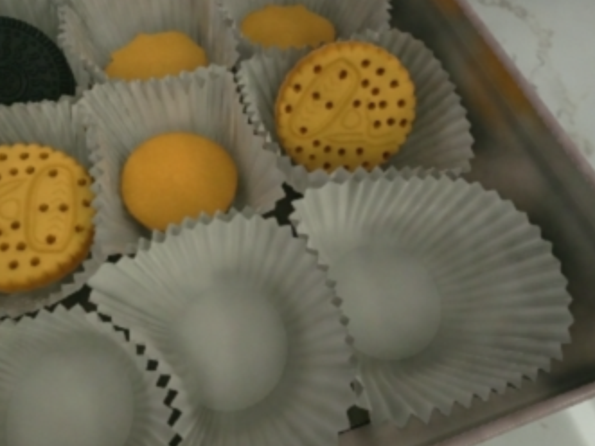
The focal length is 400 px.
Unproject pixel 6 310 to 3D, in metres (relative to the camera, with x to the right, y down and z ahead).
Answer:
(-0.077, 0.023, 0.096)

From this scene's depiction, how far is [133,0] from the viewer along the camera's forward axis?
0.511ft

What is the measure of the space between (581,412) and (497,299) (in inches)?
1.85

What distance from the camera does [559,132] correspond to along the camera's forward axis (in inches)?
4.52

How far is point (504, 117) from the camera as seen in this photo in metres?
0.132

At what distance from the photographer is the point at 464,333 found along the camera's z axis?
14.4cm

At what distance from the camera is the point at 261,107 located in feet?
0.511

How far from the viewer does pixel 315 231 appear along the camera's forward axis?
0.138m

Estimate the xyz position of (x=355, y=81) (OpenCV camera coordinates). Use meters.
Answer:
(0.017, -0.047, 0.137)

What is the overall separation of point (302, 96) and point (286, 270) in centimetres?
5.9

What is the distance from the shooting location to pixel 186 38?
16.3 centimetres

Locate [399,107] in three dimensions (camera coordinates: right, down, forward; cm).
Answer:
(3.3, -4.0, 14.3)

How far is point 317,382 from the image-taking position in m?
0.121

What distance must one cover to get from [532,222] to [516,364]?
4.2 cm

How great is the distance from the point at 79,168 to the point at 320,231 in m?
0.083

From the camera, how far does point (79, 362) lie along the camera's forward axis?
0.413 feet

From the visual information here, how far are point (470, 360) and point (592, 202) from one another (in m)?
0.055
